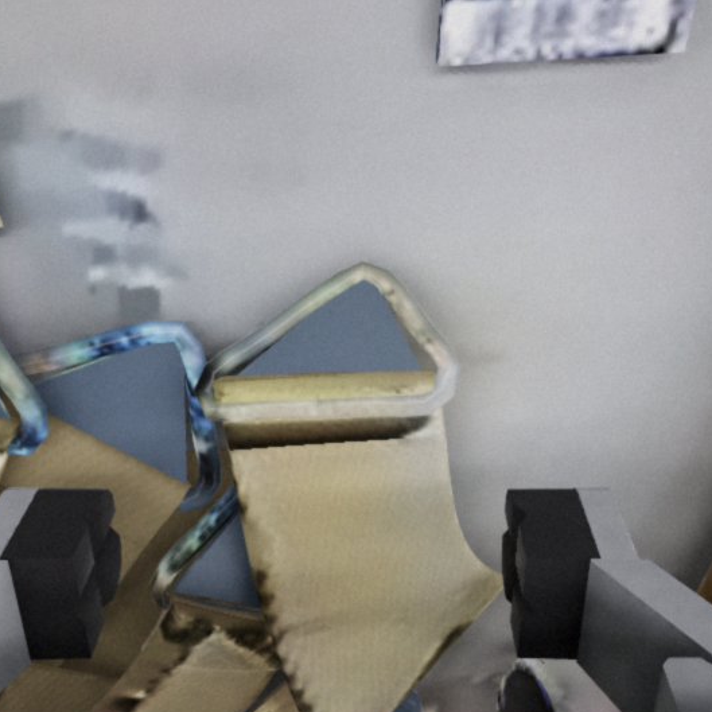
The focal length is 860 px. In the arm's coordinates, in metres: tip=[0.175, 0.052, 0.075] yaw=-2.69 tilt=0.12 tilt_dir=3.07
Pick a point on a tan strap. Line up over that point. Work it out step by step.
Tan strap: at (310, 435)
Spot straight below the gripper: (305, 420)
Gap right in the image ~ 0.000 m
Gap up in the image ~ -0.004 m
Image right, in the arm's axes = (cos(yaw), sin(yaw)) = (cos(-2.69), sin(-2.69)) = (-0.900, -0.436)
Image up, in the arm's axes = (-sin(yaw), cos(yaw)) = (0.436, -0.900)
Move = gap right * image right + gap up * image up = 0.000 * (-0.900, -0.436) + (-0.004) * (0.436, -0.900) = (-0.002, 0.004) m
Goal = tip + move = (0.175, 0.052) + (-0.002, 0.004) = (0.173, 0.056) m
Length of the move = sqrt((-0.002)**2 + 0.004**2) = 0.004 m
Already lined up (within 0.02 m)? 0.004 < 0.02, so yes
